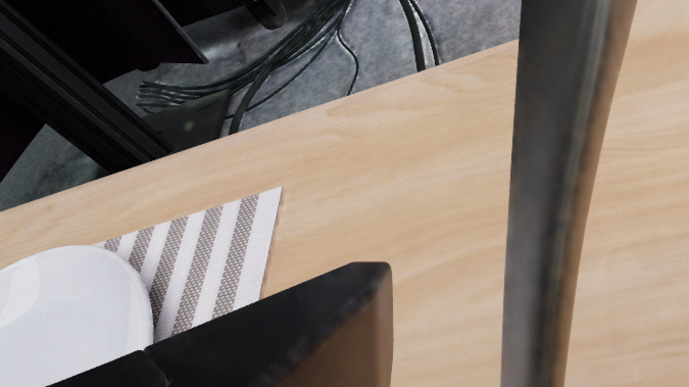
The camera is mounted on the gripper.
With the gripper as reference, point (x=259, y=231) sits to the left.
The left/right displacement of point (x=93, y=351) relative to the tool tip is 18.6 centimeters to the left.
The along-axis distance from the fingertips to point (x=93, y=351) works out to 28.3 centimeters.
Measured from the camera, point (x=259, y=231) is 40.4 centimeters away.
The TCP, moving up or down in the tool frame to center on point (x=93, y=351), needs to go 14.5 centimeters down.
